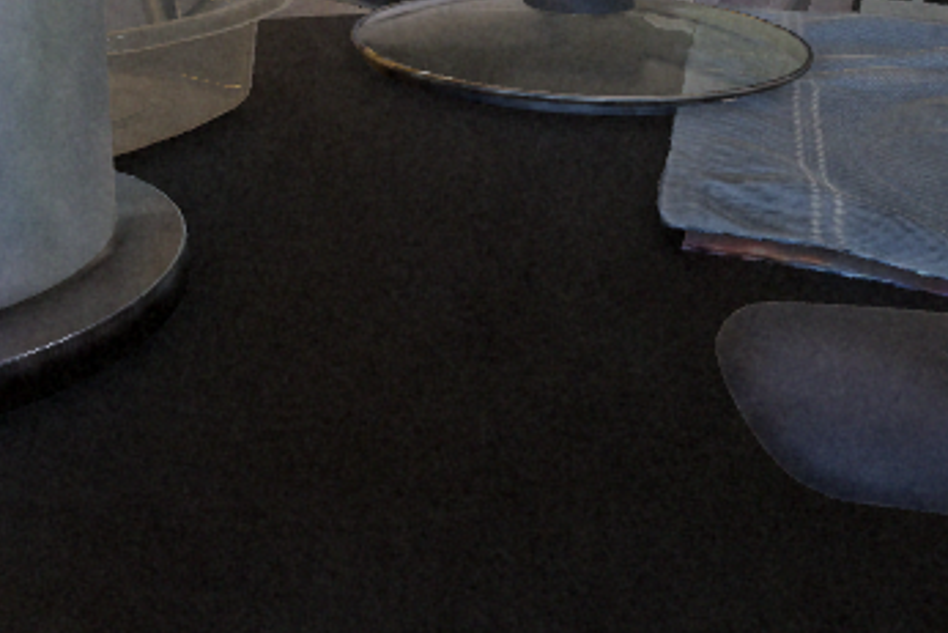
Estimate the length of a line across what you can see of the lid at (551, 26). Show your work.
Physical span ≈ 26.6 cm
Endpoints: (361, 16), (804, 41)
Span in pixels = √((804 − 361)² + (41 − 16)²) = 444 px
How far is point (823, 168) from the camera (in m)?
0.422
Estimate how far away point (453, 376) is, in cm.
27.7
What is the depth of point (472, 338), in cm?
29.6
